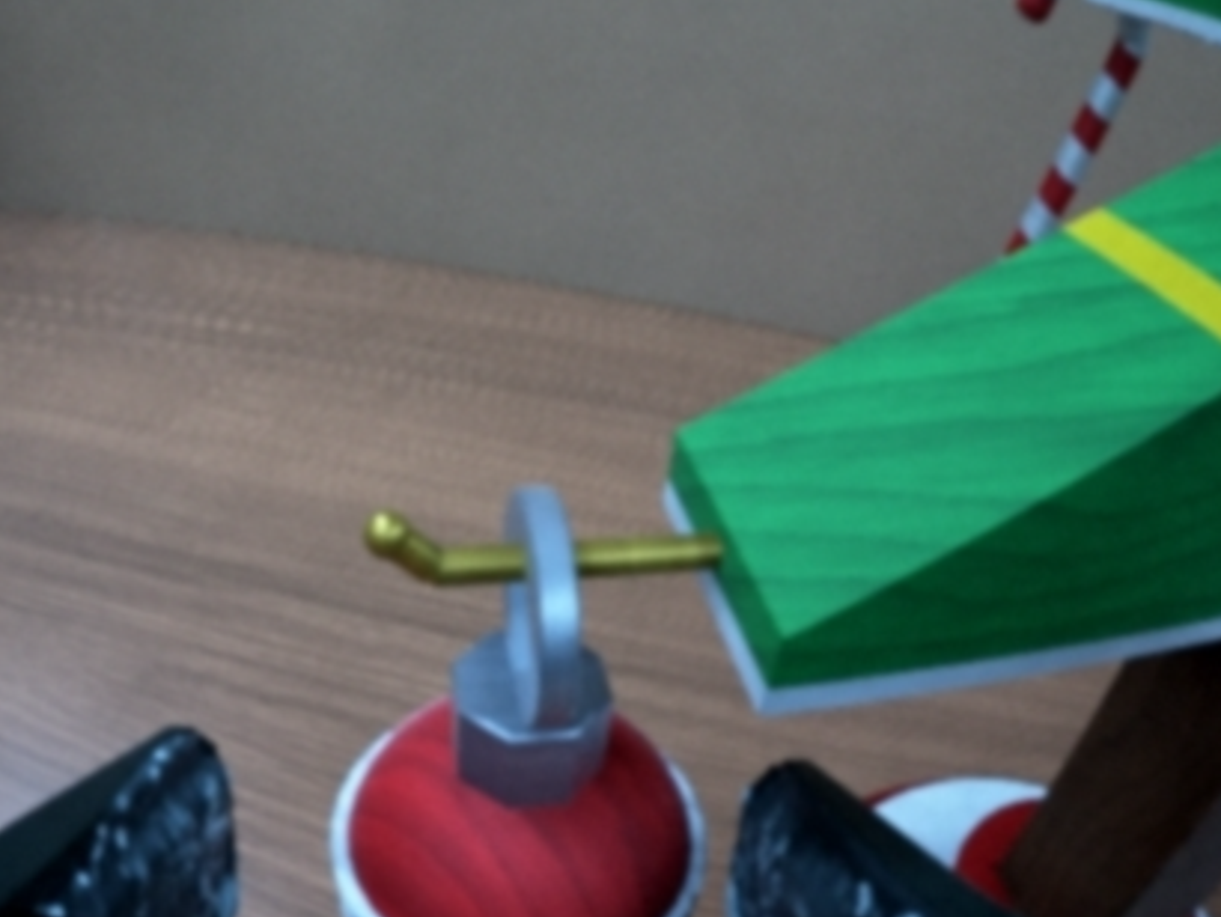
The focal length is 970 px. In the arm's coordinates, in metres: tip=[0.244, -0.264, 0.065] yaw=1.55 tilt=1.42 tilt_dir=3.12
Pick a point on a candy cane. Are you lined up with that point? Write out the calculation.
Candy cane: at (1049, 192)
Where the gripper would land if lowered vertically: (485, 842)
Error right in the image ≈ 0.090 m
Error up in the image ≈ 0.089 m
Image right, in the arm's axes = (cos(yaw), sin(yaw)) = (cos(1.55), sin(1.55)) = (0.021, 1.000)
Image up, in the arm's axes = (-sin(yaw), cos(yaw)) = (-1.000, 0.021)
Move = error right × image right + error up × image up = 0.090 × (0.021, 1.000) + 0.089 × (-1.000, 0.021) = (-0.087, 0.092) m
New position = tip + move = (0.244, -0.264) + (-0.087, 0.092) = (0.157, -0.172) m
Length of the move = √((-0.087)² + 0.092²) = 0.127 m
Lined up (within 0.02 m)? 0.127 ≥ 0.02, so no
